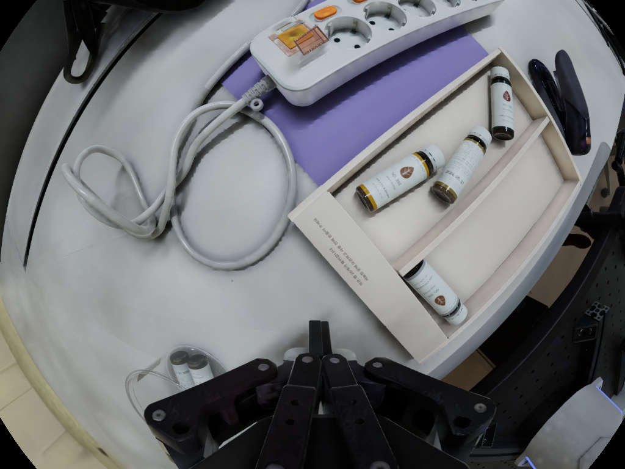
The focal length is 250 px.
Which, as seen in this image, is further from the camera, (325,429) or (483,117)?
(483,117)

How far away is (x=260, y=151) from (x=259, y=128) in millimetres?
23

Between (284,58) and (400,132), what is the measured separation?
0.11m

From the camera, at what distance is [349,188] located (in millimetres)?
207

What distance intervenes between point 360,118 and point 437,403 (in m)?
0.21

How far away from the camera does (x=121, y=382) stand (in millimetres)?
265

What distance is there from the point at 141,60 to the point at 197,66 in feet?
0.32

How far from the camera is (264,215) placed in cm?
22.1

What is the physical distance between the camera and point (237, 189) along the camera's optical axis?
219 millimetres

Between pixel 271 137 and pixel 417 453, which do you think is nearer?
pixel 417 453

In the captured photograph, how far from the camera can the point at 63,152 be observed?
0.744ft

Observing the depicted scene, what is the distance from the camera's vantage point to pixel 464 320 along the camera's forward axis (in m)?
0.20

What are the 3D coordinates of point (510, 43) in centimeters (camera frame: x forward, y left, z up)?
(17.7, -25.3, 24.4)

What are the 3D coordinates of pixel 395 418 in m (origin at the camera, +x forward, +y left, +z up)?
(0.084, -0.036, -0.080)

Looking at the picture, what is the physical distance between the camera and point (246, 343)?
0.779ft

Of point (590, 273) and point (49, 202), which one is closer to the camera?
point (590, 273)

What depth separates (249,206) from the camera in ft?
0.72
